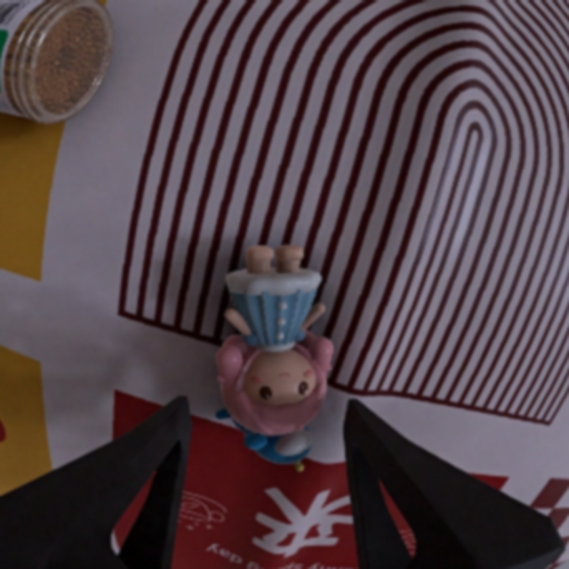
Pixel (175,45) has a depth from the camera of 9 cm.
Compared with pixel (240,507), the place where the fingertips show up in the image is higher.
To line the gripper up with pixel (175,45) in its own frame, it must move 12 cm up.
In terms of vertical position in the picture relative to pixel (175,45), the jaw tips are further down.
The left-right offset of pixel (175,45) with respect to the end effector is 3 cm left.
